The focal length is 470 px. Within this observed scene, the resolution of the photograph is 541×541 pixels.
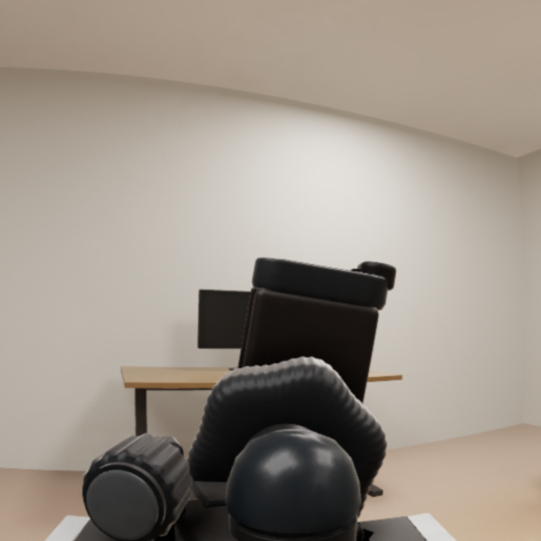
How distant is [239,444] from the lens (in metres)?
0.10

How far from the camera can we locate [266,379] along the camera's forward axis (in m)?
0.10

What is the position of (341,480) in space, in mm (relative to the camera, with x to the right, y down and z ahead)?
(11, 33, 67)

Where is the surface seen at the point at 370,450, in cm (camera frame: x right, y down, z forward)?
(2.2, 3.9, 9.5)

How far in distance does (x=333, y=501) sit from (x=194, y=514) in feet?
0.09

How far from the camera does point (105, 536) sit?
0.07 meters

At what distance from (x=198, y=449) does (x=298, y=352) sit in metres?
0.04

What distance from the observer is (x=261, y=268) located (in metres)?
0.13

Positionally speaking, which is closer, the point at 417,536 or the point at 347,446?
the point at 417,536

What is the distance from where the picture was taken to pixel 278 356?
0.12 m

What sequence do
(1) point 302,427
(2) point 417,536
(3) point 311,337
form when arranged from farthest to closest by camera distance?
(3) point 311,337 → (1) point 302,427 → (2) point 417,536

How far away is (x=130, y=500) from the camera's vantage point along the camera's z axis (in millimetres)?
62

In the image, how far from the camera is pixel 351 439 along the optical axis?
9.5 cm

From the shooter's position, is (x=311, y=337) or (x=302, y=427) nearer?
(x=302, y=427)

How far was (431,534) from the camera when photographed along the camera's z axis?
0.227 feet

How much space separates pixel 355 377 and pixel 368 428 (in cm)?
2.7

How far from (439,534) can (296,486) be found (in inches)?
1.15

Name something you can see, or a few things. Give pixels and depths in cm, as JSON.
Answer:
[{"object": "black stand", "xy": [271, 500], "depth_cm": 6.4}]
